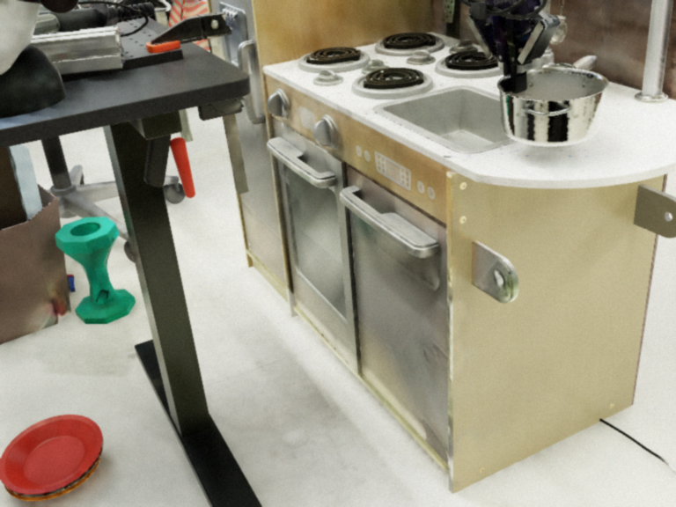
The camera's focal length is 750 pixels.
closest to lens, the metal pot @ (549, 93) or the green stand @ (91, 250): metal pot
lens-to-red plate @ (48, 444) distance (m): 1.3
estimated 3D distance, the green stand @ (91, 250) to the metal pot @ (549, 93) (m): 1.1
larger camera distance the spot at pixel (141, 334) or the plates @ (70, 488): spot at pixel (141, 334)
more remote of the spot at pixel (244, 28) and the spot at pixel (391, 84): spot at pixel (244, 28)
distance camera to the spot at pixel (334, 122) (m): 1.2
